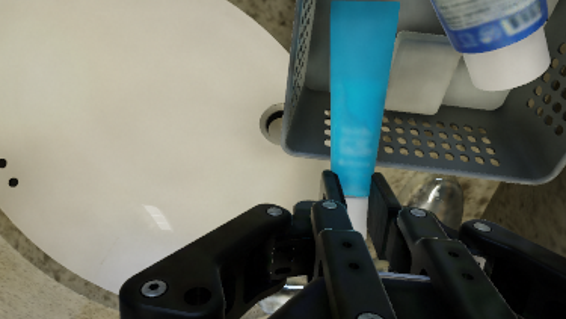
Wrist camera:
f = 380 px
[request] Work out how far the blue tube at (361, 70) is from the camera's viewpoint.
[reply] approximately 16.2 cm
[request] The blue tube at (361, 70) from the point at (17, 180), distance?
[reply] approximately 40.5 cm
[request] Say the depth of the point at (341, 301).
[reply] approximately 7.8 cm
[request] How far away from the viewer does the point at (459, 286) sit?
[reply] approximately 8.6 cm
[request] camera to the point at (255, 235) distance pls
[reply] approximately 10.9 cm
[request] How far does the camera sit from the point at (17, 180)?
[reply] approximately 40.2 cm
[request] So how far is the point at (526, 97) from the point at (459, 286)?
[reply] approximately 18.4 cm
[request] Is the point at (350, 79) more remote from the camera than the point at (526, 97)?
[reply] no
